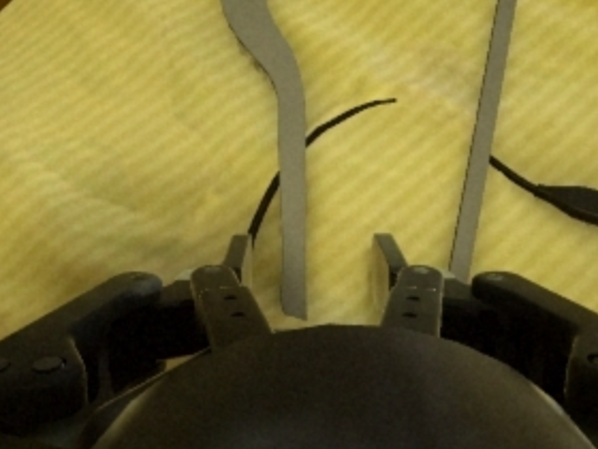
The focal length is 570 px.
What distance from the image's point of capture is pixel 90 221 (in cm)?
24.9

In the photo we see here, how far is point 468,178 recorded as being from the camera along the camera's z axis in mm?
251

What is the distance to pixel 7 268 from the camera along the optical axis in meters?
0.25

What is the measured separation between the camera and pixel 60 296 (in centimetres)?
24.4

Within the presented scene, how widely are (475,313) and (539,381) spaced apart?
2.2 centimetres

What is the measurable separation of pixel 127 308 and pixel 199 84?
154 millimetres

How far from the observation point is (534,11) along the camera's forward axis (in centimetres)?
27.1

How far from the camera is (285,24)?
0.28 m

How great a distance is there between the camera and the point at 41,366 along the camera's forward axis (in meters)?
0.10

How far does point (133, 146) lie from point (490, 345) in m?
0.18

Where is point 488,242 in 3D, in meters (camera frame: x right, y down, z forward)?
(0.082, 0.007, 0.250)

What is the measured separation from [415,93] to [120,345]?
0.574 feet

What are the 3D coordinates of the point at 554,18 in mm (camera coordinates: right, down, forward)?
(123, -100, 272)

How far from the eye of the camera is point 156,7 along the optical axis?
0.919 ft

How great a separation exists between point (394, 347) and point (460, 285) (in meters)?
0.10

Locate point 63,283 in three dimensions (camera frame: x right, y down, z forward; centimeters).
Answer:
(-10.1, 2.5, 24.5)

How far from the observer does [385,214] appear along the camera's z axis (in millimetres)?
252

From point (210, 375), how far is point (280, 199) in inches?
7.38
